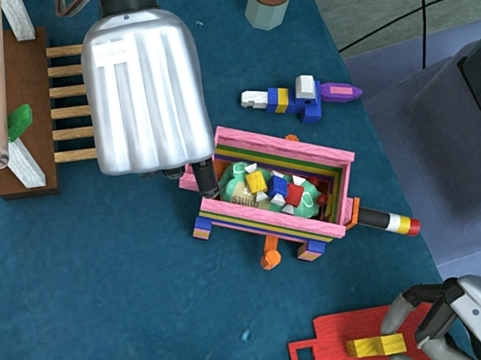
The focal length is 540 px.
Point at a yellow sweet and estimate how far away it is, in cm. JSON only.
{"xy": [258, 180], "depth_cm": 51.5}
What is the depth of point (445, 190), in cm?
77.2
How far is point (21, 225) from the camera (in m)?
0.591
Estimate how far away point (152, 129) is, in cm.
35.9
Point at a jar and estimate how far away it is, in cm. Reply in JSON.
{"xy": [267, 18], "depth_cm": 64.2}
